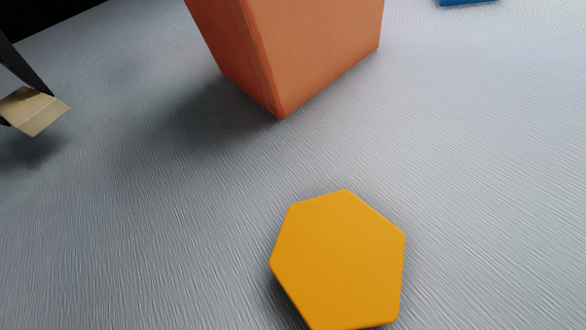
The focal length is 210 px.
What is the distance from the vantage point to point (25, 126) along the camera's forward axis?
0.15 meters

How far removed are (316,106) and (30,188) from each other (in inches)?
8.58

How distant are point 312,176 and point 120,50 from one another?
325 mm

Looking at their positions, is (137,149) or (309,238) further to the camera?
(137,149)

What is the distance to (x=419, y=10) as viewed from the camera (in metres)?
0.19

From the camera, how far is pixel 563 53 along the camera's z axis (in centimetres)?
12.6

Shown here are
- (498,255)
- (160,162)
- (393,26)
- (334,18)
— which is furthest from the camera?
(393,26)

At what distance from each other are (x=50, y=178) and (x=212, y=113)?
0.424ft

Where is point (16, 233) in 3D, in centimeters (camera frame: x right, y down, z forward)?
(-17.6, 4.3, 13.5)

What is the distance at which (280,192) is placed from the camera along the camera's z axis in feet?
0.37

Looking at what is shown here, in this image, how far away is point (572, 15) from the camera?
14.3 cm

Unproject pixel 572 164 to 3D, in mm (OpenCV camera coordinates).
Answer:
(124, 0, 91)

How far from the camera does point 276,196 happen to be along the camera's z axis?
0.11 meters

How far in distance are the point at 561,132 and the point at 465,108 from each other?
40 millimetres

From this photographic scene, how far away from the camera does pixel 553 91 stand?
0.11 m

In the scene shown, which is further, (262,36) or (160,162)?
(160,162)

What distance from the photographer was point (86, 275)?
11.0cm
